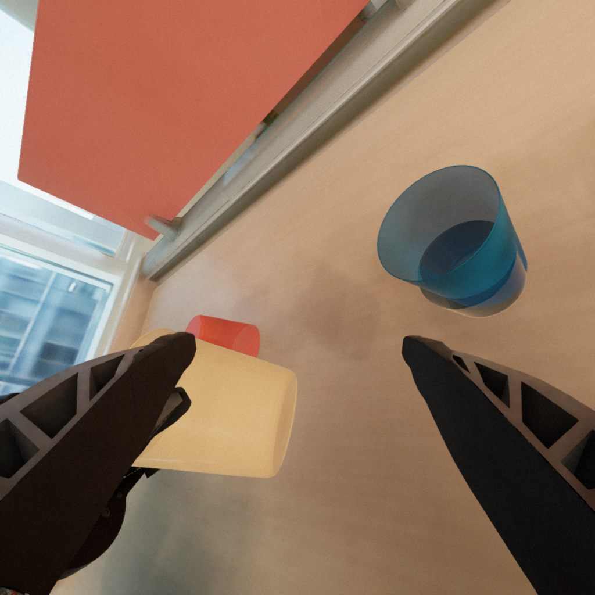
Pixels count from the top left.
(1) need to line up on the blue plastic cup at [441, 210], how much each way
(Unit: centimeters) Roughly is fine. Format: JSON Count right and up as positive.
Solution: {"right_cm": 11, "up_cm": 4}
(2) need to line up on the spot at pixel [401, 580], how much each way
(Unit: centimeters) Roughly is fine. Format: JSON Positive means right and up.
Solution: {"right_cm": 7, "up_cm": -19}
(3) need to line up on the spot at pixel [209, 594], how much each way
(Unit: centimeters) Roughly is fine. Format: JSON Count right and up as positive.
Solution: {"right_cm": -9, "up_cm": -36}
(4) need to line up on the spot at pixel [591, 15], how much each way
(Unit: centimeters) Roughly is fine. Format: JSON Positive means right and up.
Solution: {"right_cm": 23, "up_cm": 18}
